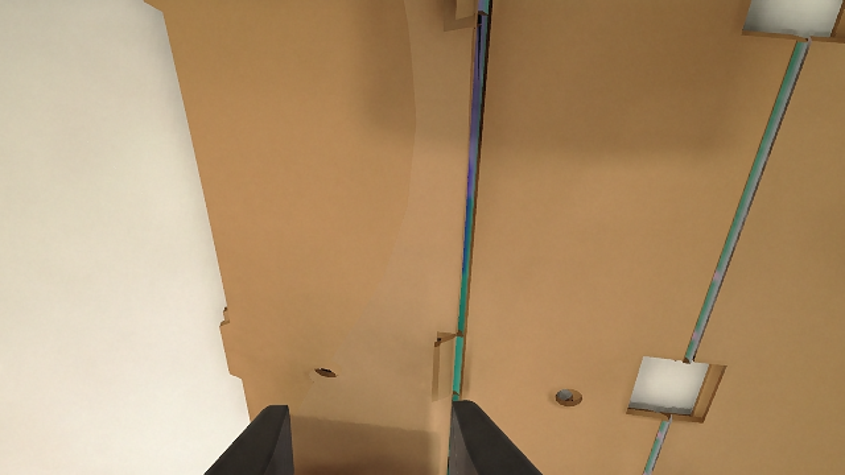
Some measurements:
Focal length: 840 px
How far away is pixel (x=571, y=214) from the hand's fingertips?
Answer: Approximately 17 centimeters
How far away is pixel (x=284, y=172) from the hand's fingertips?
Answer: Approximately 18 centimeters
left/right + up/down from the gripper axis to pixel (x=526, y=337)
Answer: 6 centimeters to the right, 11 centimeters down
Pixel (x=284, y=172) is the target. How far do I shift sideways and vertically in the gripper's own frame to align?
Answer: 3 centimeters to the left, 3 centimeters down
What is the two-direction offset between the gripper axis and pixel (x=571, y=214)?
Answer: 7 centimeters to the right, 4 centimeters down
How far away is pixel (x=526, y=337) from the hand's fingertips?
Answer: Approximately 21 centimeters
